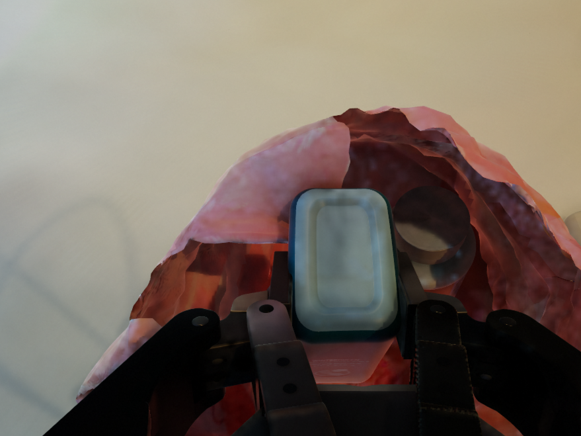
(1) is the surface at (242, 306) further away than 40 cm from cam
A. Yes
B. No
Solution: B
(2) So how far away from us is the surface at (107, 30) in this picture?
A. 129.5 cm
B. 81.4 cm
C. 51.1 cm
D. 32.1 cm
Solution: C
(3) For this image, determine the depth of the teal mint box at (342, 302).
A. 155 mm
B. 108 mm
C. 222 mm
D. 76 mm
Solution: A
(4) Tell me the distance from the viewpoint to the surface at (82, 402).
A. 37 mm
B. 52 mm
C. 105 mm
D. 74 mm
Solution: C
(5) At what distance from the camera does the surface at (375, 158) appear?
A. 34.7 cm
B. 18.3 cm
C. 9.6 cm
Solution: A
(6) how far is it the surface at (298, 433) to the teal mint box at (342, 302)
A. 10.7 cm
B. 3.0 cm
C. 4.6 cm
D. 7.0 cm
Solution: D
